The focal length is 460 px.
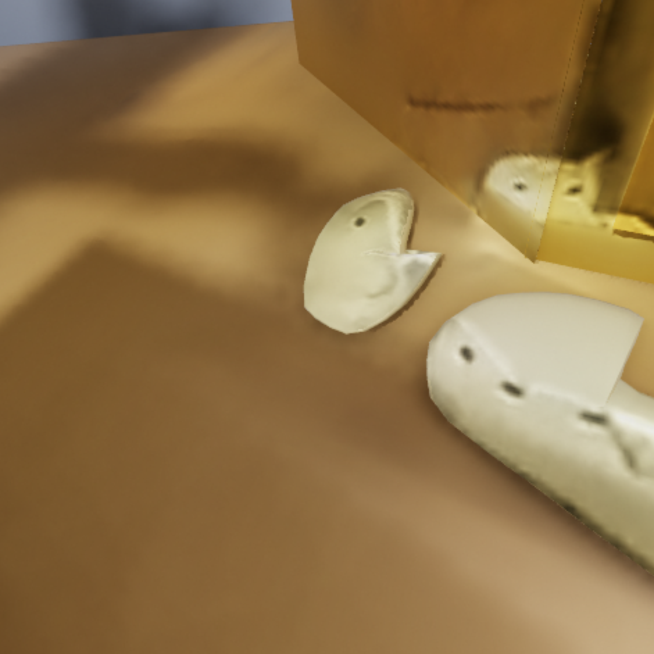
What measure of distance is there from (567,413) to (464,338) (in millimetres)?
88

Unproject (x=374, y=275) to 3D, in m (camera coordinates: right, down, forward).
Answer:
(0.048, -0.052, 0.447)

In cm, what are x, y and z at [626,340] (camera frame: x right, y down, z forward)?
(22.7, 0.7, 37.7)

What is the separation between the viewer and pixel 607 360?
364mm

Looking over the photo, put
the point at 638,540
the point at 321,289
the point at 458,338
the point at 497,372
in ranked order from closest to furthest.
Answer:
the point at 638,540
the point at 497,372
the point at 458,338
the point at 321,289

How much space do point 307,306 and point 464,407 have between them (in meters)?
0.163

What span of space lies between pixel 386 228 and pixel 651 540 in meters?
0.324

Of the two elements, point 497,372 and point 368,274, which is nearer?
point 497,372

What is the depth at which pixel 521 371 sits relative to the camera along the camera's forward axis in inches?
14.34

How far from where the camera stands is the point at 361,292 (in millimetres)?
434

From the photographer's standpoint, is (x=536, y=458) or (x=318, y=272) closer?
(x=536, y=458)

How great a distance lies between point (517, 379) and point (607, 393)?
0.055 meters

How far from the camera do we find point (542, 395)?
0.349 m

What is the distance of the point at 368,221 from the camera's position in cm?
50.7

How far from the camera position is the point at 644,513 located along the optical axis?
29.6 centimetres

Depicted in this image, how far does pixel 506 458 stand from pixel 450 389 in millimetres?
59

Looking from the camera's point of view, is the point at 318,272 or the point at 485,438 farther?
the point at 318,272

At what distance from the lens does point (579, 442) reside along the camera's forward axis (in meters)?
0.325

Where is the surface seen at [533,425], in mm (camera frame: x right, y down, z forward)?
(140, 63, 335)

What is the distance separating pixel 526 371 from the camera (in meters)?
0.364

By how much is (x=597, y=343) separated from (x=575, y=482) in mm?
118

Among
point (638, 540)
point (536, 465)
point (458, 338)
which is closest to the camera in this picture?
point (638, 540)

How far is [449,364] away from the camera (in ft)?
1.240
